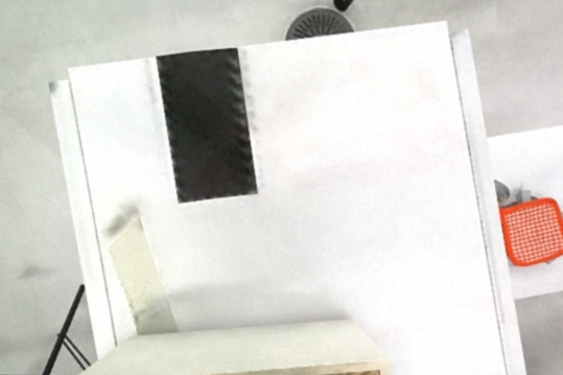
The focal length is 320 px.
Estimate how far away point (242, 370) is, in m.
0.13
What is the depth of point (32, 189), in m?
0.98
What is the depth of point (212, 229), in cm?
19.0
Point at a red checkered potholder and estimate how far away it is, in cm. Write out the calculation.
Position in the image: (529, 220)
Endpoints: (528, 201), (541, 263)
Apparent span = √((541 − 528)² + (263 − 201)²) = 63 px
Physical span ≈ 10.9 cm
Distance from the camera = focal length × physical span / apparent span = 320 × 10.9 / 63 = 55.4 cm
